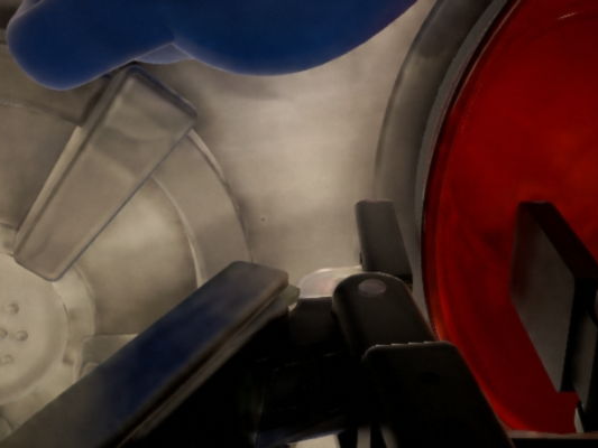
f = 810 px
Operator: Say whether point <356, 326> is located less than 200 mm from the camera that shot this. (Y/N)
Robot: Y
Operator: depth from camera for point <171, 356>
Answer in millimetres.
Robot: 98
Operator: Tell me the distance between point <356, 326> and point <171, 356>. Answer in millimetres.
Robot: 27
